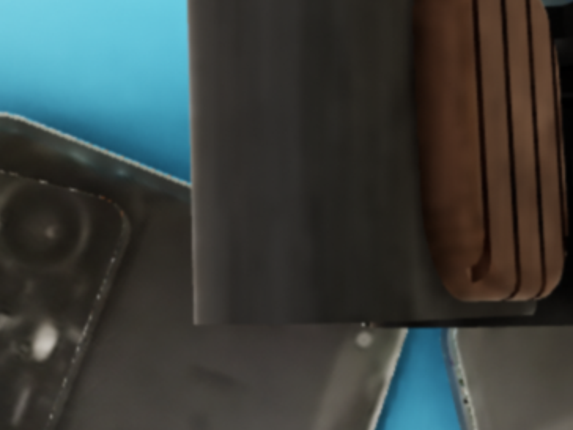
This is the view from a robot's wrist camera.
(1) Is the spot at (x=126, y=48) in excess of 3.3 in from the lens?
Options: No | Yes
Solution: Yes
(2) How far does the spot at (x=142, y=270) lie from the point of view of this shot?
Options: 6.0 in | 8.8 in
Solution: 6.0 in
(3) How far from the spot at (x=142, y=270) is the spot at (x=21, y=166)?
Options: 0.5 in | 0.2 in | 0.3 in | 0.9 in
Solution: 0.9 in
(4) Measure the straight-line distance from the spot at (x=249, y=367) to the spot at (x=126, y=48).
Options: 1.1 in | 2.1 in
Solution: 2.1 in
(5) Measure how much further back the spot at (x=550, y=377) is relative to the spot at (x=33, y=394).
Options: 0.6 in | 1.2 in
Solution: 1.2 in
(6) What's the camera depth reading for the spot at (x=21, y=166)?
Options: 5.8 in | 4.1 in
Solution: 5.8 in
